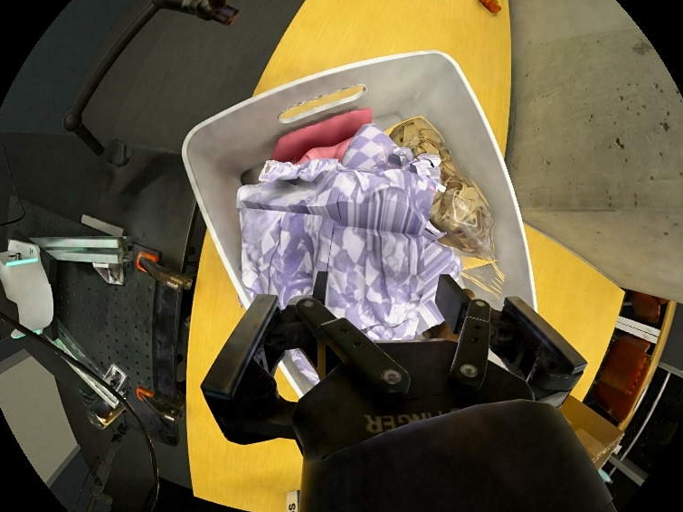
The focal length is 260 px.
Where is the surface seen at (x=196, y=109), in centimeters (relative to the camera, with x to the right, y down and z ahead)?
(-69.1, -70.2, 95.9)

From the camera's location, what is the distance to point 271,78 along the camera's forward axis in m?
0.333

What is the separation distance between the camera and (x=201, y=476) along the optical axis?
15.70 inches

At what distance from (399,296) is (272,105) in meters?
0.203

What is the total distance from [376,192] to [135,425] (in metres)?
0.682

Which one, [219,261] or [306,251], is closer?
[306,251]

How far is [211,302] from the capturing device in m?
0.363

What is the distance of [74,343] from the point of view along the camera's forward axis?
30.5cm

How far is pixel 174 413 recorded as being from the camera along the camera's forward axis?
33.2 cm

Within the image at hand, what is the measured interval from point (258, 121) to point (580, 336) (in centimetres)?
89.0

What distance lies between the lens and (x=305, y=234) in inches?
7.53

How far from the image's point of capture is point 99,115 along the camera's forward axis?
860 millimetres

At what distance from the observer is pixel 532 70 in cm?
31.1

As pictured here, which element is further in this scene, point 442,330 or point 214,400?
point 442,330

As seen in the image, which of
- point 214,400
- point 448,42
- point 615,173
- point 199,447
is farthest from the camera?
point 199,447

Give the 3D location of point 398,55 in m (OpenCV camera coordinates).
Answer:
(0.055, -0.197, 0.196)

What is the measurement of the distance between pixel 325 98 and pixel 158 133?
3.659ft

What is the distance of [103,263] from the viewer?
0.281 metres

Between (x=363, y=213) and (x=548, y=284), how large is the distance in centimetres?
52.4

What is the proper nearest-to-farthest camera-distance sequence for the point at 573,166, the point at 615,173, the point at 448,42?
the point at 615,173
the point at 573,166
the point at 448,42

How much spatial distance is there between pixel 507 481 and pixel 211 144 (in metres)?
0.291

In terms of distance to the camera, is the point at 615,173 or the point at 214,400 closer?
the point at 214,400

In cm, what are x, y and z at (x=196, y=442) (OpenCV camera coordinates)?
(-30.9, 39.6, 38.7)
